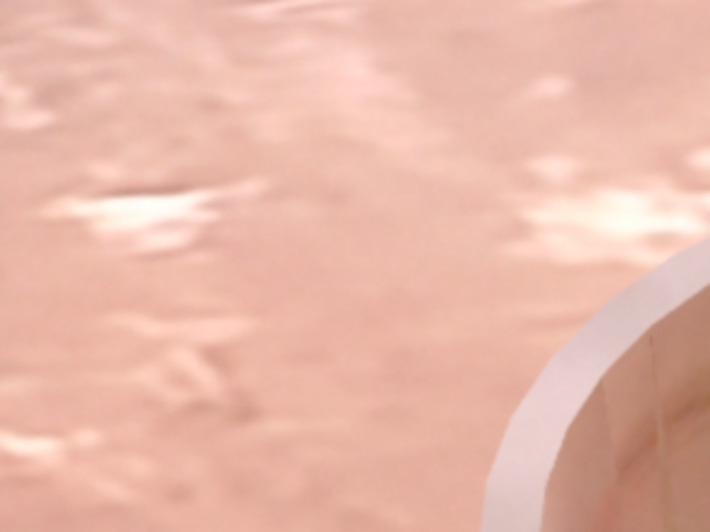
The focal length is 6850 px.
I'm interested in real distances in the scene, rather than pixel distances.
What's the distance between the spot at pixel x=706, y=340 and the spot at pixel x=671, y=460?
0.03m
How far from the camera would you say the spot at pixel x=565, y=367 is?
1.52m
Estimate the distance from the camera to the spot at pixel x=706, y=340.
1.54m
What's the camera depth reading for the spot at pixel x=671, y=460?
1.55m
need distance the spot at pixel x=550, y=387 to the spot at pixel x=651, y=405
0.03m
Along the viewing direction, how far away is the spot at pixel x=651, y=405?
1.54m
